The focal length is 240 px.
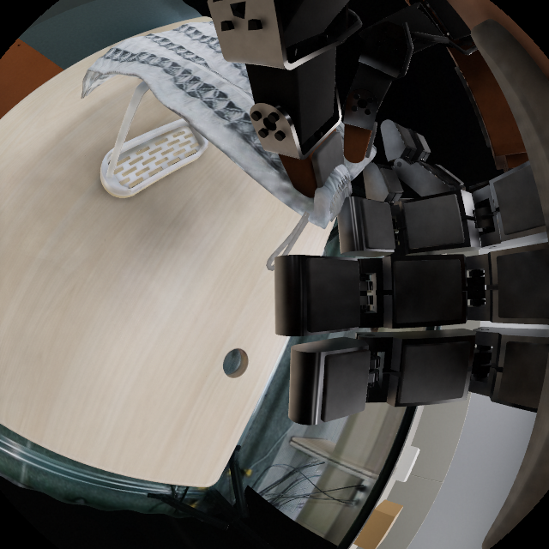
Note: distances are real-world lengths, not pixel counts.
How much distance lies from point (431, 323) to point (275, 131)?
101mm

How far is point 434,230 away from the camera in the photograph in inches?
4.18

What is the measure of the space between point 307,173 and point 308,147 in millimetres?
14

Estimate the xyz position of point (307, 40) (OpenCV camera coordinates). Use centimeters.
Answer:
(1.2, -8.2, 5.5)

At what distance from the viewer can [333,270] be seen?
85 millimetres

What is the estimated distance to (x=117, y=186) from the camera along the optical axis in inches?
8.93

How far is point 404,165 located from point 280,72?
16.6 centimetres

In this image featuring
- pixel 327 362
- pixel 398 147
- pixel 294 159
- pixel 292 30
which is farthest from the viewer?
pixel 398 147

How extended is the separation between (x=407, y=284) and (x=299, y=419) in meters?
0.07

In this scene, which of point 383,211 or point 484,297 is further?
point 383,211

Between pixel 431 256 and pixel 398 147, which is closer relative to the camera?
pixel 431 256

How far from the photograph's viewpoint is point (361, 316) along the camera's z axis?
10.1 cm

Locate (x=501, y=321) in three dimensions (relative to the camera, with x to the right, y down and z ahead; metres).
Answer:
(0.096, 0.020, 0.068)

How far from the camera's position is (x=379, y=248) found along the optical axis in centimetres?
11.5

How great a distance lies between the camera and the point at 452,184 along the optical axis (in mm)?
162

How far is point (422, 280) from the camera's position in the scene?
0.09 meters

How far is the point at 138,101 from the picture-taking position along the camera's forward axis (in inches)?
4.45
